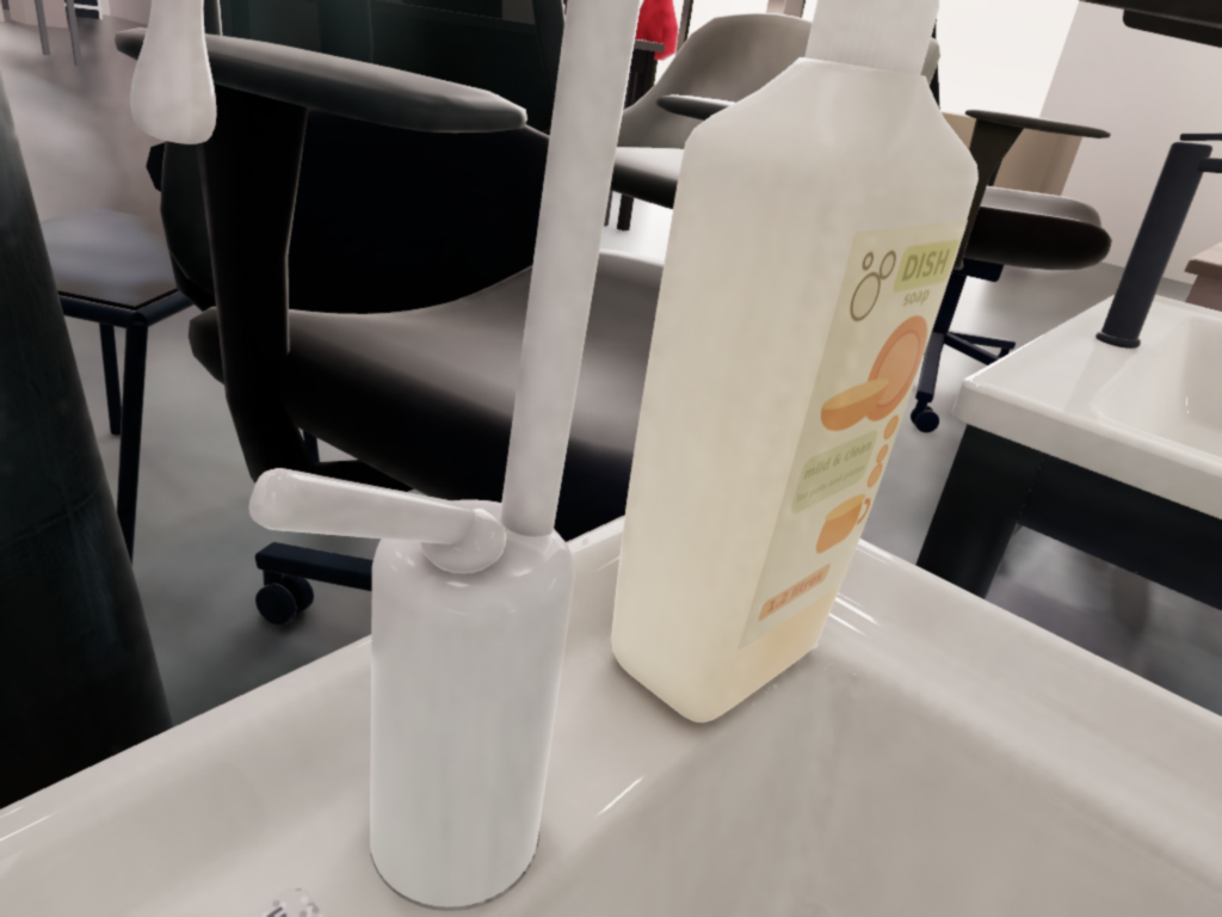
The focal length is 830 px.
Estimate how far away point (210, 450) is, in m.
1.417
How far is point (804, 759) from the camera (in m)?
0.389
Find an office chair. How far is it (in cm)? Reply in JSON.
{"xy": [1016, 237], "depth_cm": 176.9}
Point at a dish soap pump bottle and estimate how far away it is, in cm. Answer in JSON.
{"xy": [843, 262], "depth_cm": 24.4}
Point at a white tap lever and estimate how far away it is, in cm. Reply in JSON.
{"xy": [476, 542], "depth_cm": 20.4}
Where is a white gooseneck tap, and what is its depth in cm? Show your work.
Pixel: (481, 811)
Endpoints: (371, 716), (554, 720)
Span in pixels = √((554 − 371)² + (720 − 716)²) = 183 px
Real span ≈ 5.2 cm
Distance from the camera = focal length × real span ÷ span in pixels = 830 × 5.2 ÷ 183 = 23.6 cm
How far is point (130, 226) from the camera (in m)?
1.162
